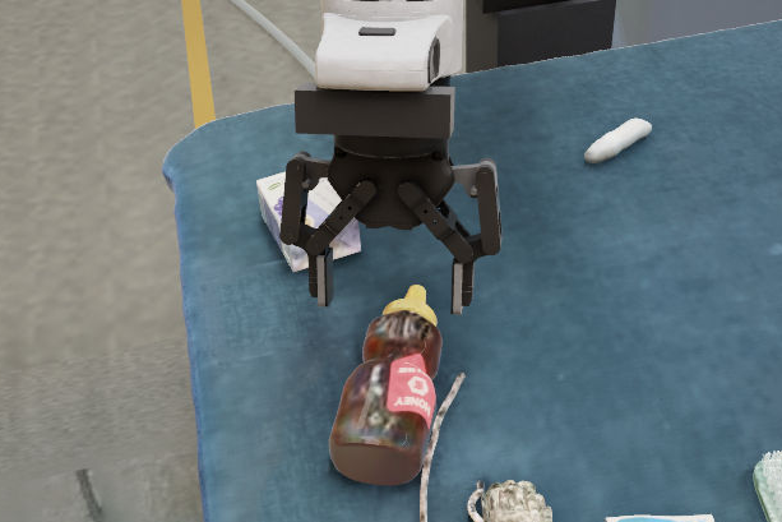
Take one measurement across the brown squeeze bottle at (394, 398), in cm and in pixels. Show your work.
Actual size ~ 6.6 cm
Opposite edges: (344, 384), (436, 410)
Size in pixels = sqrt((436 - 344)**2 + (410 - 384)**2) = 96 px
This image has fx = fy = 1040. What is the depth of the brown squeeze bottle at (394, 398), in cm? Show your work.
Distance from the camera = focal length * actual size / size in pixels = 1040 * 6.6 / 96 = 71.5 cm
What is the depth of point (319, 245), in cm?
70.1
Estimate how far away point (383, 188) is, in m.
0.680
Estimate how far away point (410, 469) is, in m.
0.691
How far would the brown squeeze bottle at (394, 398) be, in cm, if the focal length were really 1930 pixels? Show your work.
Distance from the camera = focal length * actual size / size in pixels = 1930 * 6.6 / 96 = 132.7 cm
